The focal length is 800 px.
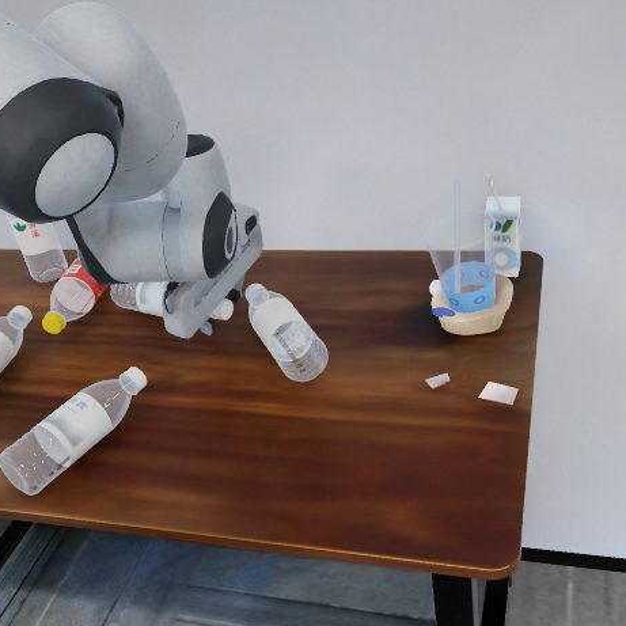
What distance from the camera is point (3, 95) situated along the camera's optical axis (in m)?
0.512

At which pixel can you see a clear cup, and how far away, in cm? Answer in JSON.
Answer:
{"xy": [455, 261], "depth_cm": 101.7}

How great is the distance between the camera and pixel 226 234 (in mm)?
924

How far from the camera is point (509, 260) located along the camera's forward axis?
1162mm

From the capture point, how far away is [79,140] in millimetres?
525

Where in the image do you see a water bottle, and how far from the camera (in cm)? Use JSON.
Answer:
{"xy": [79, 422], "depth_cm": 96.1}

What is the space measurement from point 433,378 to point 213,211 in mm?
344

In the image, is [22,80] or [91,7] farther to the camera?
[91,7]

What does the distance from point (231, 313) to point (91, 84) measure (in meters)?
0.636

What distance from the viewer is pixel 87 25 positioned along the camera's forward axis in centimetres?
60.6

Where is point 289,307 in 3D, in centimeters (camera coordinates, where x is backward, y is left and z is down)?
(-109.4, 3.2, -0.7)

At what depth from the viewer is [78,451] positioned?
95.9cm

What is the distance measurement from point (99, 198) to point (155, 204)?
17.2 centimetres

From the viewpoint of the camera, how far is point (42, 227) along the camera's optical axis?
133.3 centimetres

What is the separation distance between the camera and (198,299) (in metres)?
1.068

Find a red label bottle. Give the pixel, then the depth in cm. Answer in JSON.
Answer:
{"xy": [82, 292], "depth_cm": 123.6}

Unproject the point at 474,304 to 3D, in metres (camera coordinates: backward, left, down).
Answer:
(-1.064, -0.215, -0.011)

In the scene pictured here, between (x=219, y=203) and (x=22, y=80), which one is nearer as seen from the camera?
(x=22, y=80)

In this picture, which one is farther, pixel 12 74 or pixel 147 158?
pixel 147 158

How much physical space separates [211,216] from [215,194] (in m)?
0.044

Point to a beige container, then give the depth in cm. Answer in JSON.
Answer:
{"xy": [497, 314], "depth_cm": 104.7}
